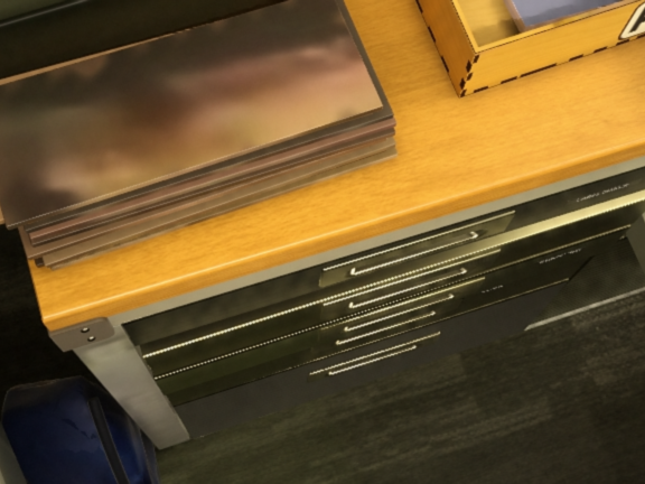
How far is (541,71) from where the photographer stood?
88.8cm

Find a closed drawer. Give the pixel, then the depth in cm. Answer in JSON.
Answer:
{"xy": [486, 222], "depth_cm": 93.0}

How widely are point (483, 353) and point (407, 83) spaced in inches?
39.24

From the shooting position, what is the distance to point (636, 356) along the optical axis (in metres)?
1.790

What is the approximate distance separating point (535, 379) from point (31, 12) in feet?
4.188

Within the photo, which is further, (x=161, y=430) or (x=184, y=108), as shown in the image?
(x=161, y=430)

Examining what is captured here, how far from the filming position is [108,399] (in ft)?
3.965

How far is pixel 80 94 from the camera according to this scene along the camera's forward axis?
776 mm

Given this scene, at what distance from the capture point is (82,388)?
1.174 metres

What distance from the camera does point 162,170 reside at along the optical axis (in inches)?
29.76

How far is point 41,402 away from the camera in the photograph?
1.182 metres

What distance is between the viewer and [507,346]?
178.6 centimetres

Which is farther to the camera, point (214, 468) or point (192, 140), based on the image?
point (214, 468)

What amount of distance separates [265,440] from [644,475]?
0.692 meters

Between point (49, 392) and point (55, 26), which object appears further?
point (49, 392)

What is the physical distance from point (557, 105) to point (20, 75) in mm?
475

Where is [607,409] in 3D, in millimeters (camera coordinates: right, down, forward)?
(531, 312, 1753)

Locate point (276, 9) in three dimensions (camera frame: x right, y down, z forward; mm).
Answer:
(-40, -199, 812)

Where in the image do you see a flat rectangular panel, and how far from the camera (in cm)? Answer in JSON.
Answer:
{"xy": [58, 236], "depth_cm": 76.5}
